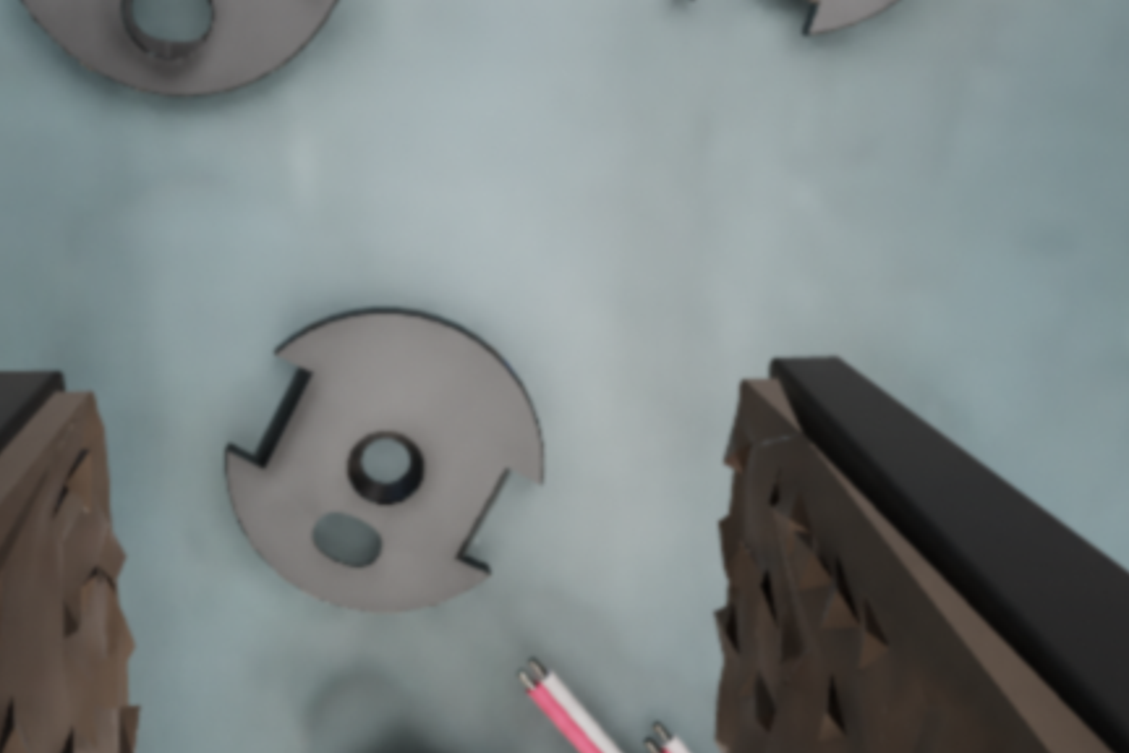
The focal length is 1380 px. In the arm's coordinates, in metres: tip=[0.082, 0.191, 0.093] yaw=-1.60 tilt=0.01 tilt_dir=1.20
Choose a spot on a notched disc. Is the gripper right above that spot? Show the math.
Notched disc: pixel (471, 461)
Spot straight below the gripper: (425, 450)
Gap right in the picture ≈ 0.004 m
Gap up in the picture ≈ -0.002 m
Picture right, in the arm's axes = (cos(yaw), sin(yaw)) = (cos(-1.60), sin(-1.60)) = (-0.029, -1.000)
Picture up, in the arm's axes = (-sin(yaw), cos(yaw)) = (1.000, -0.029)
Move = gap right * picture right + gap up * picture up = 0.004 * (-0.029, -1.000) + (-0.002) * (1.000, -0.029) = (-0.002, -0.004) m
Target = tip + move = (0.082, 0.191) + (-0.002, -0.004) = (0.080, 0.187) m
Distance to move = sqrt((-0.002)^2 + (-0.004)^2) = 0.004 m
Lined up (within 0.02 m)? 0.004 < 0.02, so yes
